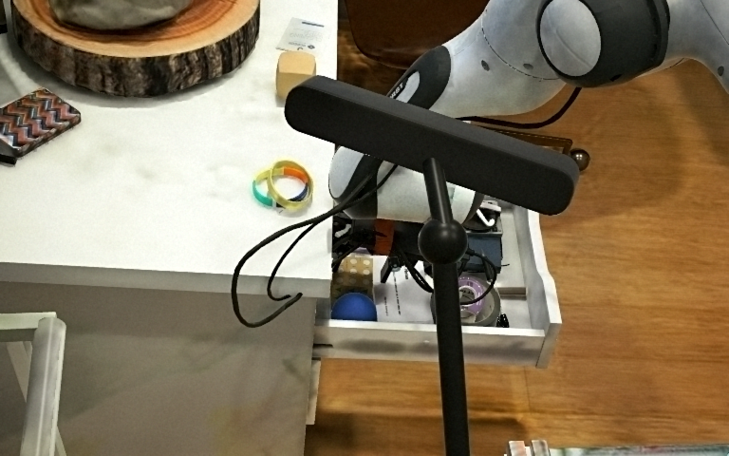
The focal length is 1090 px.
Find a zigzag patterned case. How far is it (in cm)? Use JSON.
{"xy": [30, 128], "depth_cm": 138.4}
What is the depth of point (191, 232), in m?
1.302
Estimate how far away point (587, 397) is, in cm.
211.3
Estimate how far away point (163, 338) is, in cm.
144.3
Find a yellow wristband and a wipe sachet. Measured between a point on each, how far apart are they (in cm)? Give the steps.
Yellow wristband: pixel (270, 185), depth ≈ 133.5 cm
Wipe sachet: pixel (312, 37), depth ≈ 159.1 cm
Offset in the image plane ≈ 22.9 cm
Depth offset = 159.1 − 133.5 = 25.6 cm
Straight-line distance = √(offset in the image plane² + depth offset²) = √(22.9² + 25.6²) = 34.3 cm
